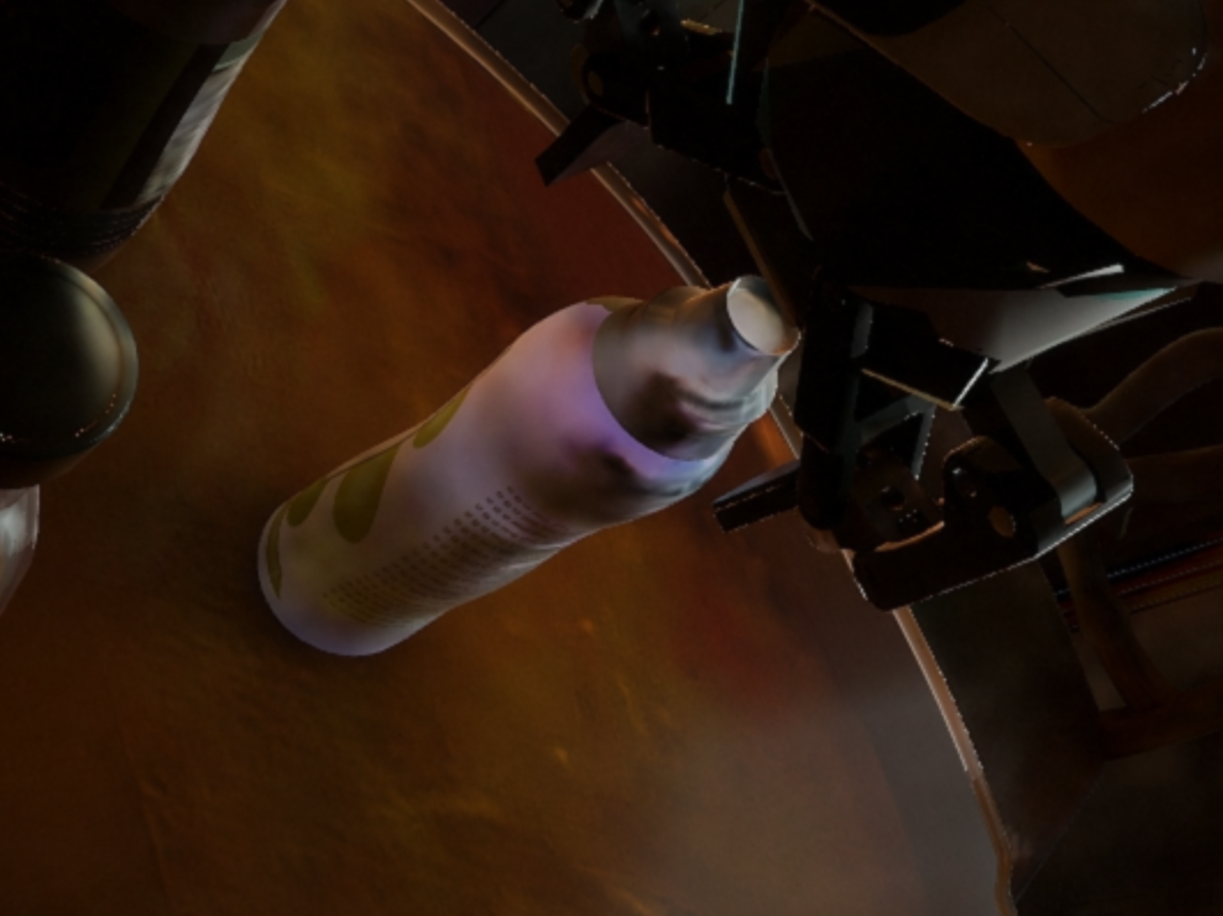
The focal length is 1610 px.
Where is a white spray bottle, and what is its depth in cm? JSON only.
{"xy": [545, 455], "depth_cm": 37.3}
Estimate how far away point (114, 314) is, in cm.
26.0
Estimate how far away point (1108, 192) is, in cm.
20.0
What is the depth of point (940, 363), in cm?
28.3
